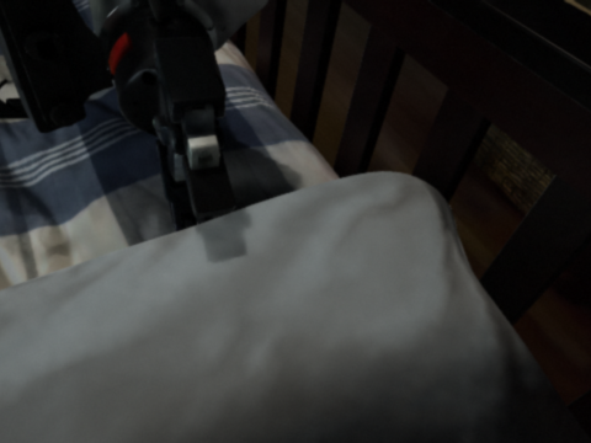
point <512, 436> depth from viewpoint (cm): 19.9
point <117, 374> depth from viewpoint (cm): 19.6
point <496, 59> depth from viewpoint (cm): 28.4
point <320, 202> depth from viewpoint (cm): 29.8
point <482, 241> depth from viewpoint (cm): 137.7
